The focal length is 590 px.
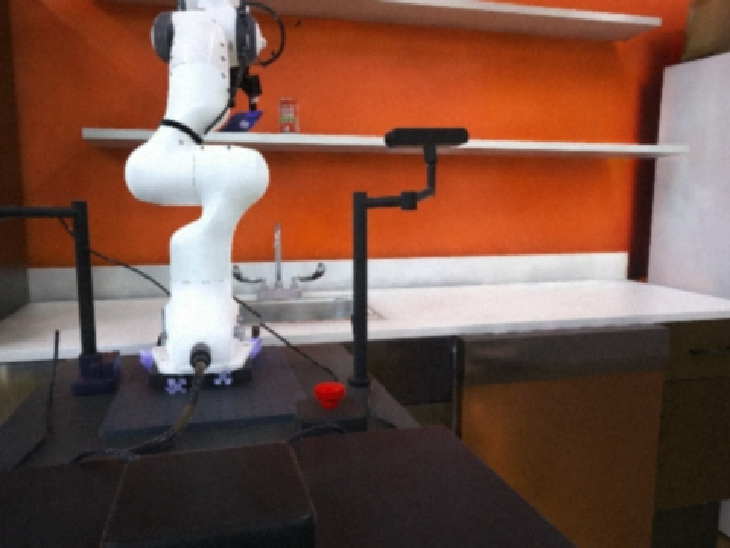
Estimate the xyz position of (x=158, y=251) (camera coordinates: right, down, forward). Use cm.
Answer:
(-66.8, -7.2, 190.4)

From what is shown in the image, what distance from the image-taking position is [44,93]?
5.771 feet

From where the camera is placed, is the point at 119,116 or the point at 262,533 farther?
the point at 119,116

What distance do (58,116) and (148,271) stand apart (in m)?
0.54

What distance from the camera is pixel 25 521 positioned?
1.421 ft

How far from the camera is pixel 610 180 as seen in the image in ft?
7.54

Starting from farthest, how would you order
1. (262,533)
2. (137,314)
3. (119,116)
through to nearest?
(119,116) > (137,314) > (262,533)

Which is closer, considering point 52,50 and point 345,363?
point 345,363

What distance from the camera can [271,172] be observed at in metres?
1.96

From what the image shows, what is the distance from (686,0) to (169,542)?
2.65 m

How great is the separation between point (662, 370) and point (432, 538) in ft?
4.78

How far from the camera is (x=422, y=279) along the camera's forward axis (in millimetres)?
2136

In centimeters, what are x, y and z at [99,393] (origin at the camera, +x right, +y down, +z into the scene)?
(-45.9, 20.6, 101.5)

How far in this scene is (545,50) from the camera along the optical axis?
2.15 meters

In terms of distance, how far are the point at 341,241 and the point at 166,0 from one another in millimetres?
921

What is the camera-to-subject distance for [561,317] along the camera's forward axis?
5.355 ft

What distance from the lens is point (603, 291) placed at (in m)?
2.05

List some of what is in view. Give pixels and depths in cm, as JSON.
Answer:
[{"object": "drawer", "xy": [700, 352], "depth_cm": 170.5}, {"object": "red can", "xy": [285, 111], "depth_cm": 177.0}, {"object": "blue snack bag", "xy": [244, 125], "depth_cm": 173.6}]
